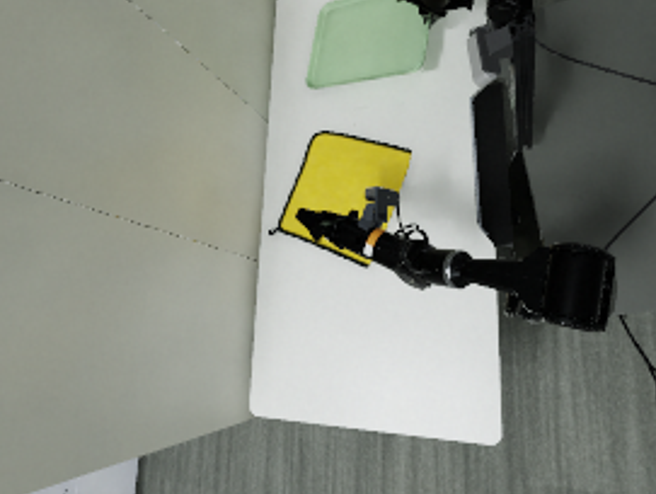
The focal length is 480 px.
Order pixel (98, 233) and the green tray at (352, 30) by distance to the camera: which is closest?
a) pixel (98, 233) b) the green tray at (352, 30)
Answer: a)
Find the depth of pixel (565, 177).
a) 0.51 metres b) 1.04 metres
Answer: b)
How much distance separates the camera from pixel (436, 83)?
a) 1.19 metres b) 0.35 metres c) 0.65 metres
Answer: a)
How much distance separates the camera from pixel (555, 13)?
a) 2.19 metres b) 0.55 metres c) 1.10 metres
Answer: c)
How distant is pixel (301, 18) from the green tray at (352, 30)?
a) 0.80 metres b) 0.32 metres c) 0.50 metres d) 0.20 metres
Answer: d)
From pixel (436, 83), how far is pixel (613, 231)?
a) 0.28 metres b) 0.53 metres
Answer: b)
